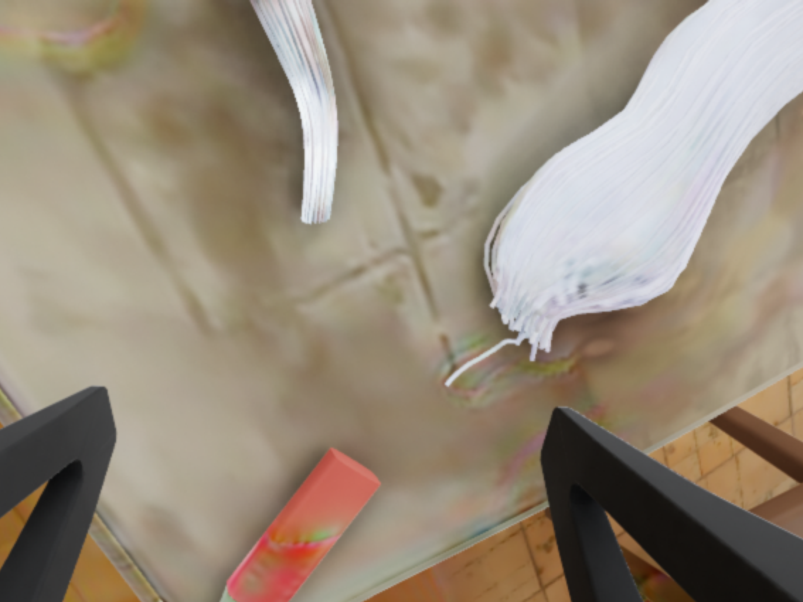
Looking through the gripper camera, what's the vertical distance between the gripper's aim line and the red rectangular block?
=> 11.6 cm down
How far should you strafe to line up with the red rectangular block?
=> 2.5 cm left
Please check if the fingers are aligned to point (550, 264) within 3.1 cm.
=> no
How far to go forward till I'm level with the red rectangular block?
=> 4.6 cm
Between point (306, 497) and point (717, 64), which sits closer to the tool tip?
=> point (306, 497)
